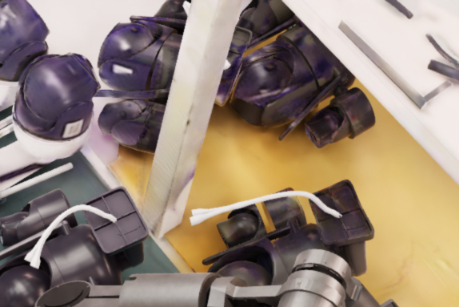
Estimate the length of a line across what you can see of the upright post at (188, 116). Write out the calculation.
Real size ≈ 5.0 cm
Endpoints: (165, 110), (208, 122)
Size in pixels = sqrt((208 - 165)^2 + (122 - 110)^2) = 45 px
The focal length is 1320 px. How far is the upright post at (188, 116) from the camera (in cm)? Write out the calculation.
Distance from the camera = focal length * real size / size in pixels = 1320 * 5.0 / 45 = 146.7 cm
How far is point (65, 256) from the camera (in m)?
1.519
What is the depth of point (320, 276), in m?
1.157
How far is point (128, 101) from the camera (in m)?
1.667
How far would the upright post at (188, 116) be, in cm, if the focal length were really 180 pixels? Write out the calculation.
Distance from the camera = focal length * real size / size in pixels = 180 * 5.0 / 45 = 20.0 cm
